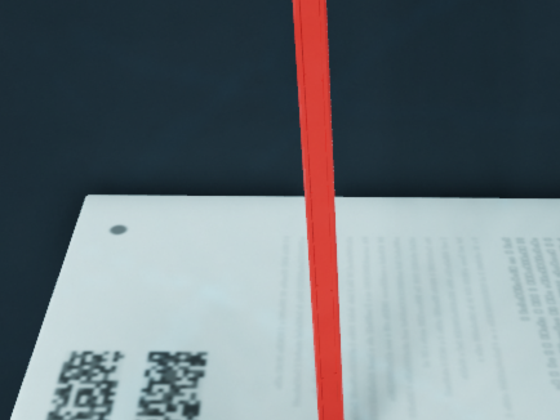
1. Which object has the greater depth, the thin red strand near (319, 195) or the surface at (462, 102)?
The surface at (462, 102)
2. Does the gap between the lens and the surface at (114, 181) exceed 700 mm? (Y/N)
N
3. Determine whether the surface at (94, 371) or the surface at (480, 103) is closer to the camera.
The surface at (94, 371)
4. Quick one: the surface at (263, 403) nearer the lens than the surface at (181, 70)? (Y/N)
Y
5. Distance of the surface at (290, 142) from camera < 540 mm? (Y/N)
Y
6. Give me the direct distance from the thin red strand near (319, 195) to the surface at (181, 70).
120 mm
